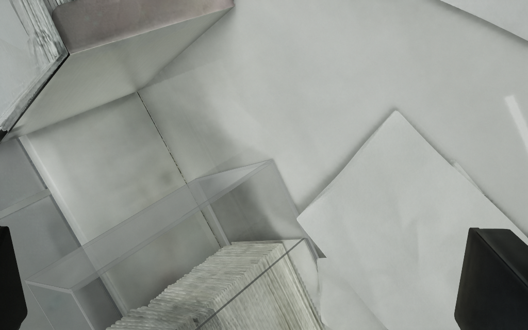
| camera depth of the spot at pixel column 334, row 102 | 26.5 centimeters |
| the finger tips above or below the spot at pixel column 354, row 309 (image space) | Above |
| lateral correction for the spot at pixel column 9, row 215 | Left |
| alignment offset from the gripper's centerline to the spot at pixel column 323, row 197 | 4.4 centimeters right, then 7.3 centimeters down |
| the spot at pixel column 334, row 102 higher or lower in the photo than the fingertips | Higher |
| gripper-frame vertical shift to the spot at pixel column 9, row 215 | 10.5 centimeters down |
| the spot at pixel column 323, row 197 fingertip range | 20.2 centimeters |
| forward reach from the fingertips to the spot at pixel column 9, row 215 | 22.3 centimeters |
